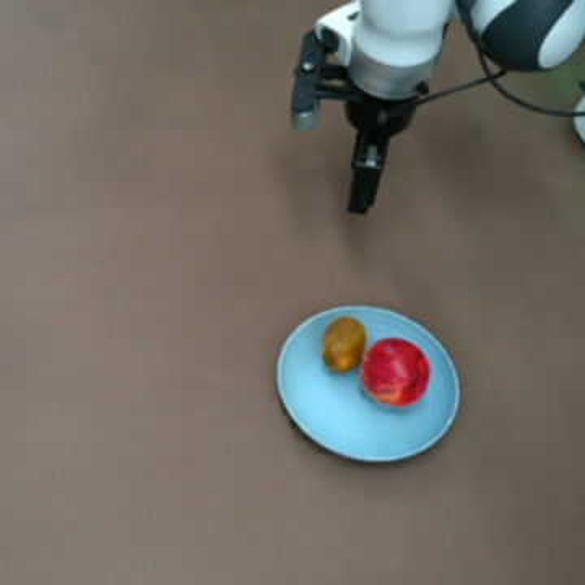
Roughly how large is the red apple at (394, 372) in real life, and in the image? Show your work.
Actual size ≈ 7.4 cm
Edge pixels: (364, 357), (425, 387)
Size in pixels = sqrt((425 - 364)^2 + (387 - 357)^2) = 68 px
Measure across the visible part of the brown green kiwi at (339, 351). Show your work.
Actual size ≈ 6.6 cm
Edge pixels: (333, 371), (352, 317)
Size in pixels = sqrt((352 - 333)^2 + (371 - 317)^2) = 57 px
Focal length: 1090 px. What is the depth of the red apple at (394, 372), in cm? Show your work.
Depth = focal length * actual size / size in pixels = 1090 * 7.4 / 68 = 118.6 cm
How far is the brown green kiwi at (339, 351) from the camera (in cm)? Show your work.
Depth = focal length * actual size / size in pixels = 1090 * 6.6 / 57 = 126.2 cm
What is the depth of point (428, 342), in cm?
122.8
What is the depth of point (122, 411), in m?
1.196
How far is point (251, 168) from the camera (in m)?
1.418
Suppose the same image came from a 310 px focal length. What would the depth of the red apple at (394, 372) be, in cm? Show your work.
Depth = focal length * actual size / size in pixels = 310 * 7.4 / 68 = 33.7 cm
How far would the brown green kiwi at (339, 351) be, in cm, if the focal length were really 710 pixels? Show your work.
Depth = focal length * actual size / size in pixels = 710 * 6.6 / 57 = 82.2 cm
